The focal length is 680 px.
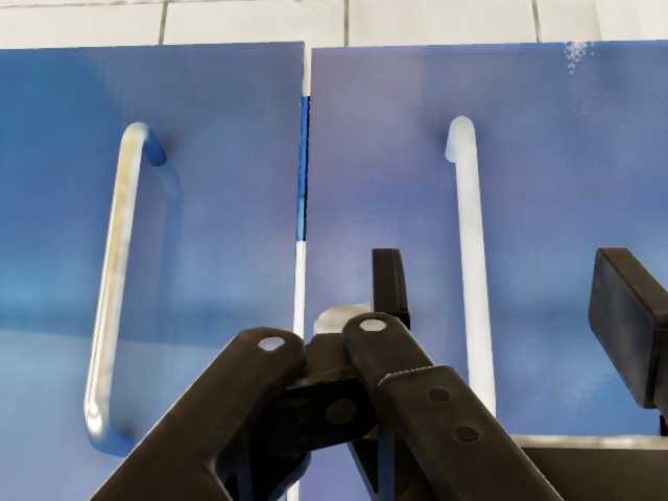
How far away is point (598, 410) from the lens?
0.676ft

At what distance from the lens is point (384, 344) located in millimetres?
117

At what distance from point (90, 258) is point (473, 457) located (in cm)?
18.4

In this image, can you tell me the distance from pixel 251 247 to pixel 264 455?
0.389 feet

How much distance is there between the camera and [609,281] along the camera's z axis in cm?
15.5

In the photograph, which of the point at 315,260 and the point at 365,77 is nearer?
the point at 315,260

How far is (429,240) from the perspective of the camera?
0.230m

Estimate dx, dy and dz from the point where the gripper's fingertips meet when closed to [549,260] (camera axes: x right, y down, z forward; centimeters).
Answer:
(3.1, -0.5, 5.4)

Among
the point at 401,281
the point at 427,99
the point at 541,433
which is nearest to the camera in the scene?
the point at 401,281

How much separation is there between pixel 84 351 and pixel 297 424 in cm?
12.8

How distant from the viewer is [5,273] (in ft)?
0.769

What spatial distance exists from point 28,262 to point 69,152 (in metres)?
0.044

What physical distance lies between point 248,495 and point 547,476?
1.81 inches

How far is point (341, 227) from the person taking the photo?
23.4cm

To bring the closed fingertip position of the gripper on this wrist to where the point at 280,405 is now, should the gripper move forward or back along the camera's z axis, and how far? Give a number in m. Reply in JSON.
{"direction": "back", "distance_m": 0.054}

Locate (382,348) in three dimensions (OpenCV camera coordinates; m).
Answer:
(0.008, 0.017, 0.116)

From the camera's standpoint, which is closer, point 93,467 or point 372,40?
point 93,467

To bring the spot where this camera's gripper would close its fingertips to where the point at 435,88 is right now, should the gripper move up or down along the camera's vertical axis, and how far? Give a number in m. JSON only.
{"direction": "up", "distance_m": 0.069}

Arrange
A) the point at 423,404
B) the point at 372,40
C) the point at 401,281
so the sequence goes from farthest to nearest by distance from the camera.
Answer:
the point at 372,40, the point at 401,281, the point at 423,404

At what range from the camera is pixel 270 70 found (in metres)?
0.261

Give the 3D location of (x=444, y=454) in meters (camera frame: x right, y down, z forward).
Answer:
(0.014, 0.026, 0.085)

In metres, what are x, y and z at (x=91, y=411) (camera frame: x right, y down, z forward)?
(-0.067, 0.044, 0.186)

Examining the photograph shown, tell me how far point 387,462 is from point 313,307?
120 millimetres

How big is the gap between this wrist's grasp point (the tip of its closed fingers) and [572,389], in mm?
61

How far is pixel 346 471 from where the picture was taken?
0.668ft

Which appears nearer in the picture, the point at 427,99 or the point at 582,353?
the point at 582,353

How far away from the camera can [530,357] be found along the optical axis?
0.700 feet
